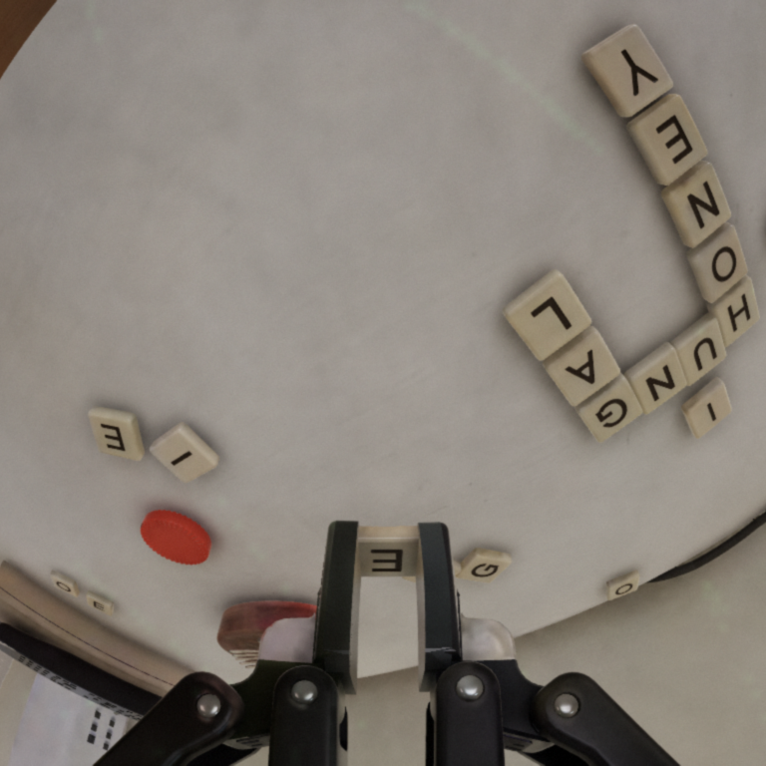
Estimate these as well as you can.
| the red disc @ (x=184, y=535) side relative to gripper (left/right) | left |
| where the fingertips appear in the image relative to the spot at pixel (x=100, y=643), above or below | above |
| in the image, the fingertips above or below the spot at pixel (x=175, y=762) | above |
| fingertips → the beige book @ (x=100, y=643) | 28.6 cm |
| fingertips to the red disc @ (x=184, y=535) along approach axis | 2.8 cm |
